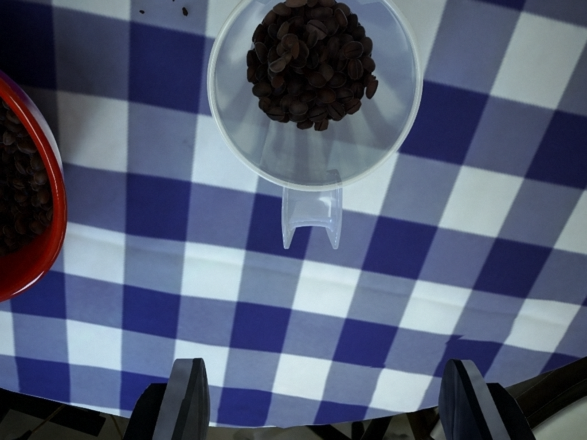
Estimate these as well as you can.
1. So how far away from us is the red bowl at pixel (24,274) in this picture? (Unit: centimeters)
25.6 cm.
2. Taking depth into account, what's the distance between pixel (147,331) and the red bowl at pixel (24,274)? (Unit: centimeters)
11.0 cm.
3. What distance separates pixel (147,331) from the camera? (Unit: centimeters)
34.3 cm.
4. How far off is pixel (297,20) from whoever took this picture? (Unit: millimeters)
216 mm.
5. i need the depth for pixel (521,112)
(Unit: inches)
10.4 in.
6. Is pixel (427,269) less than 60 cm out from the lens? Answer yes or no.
Yes.
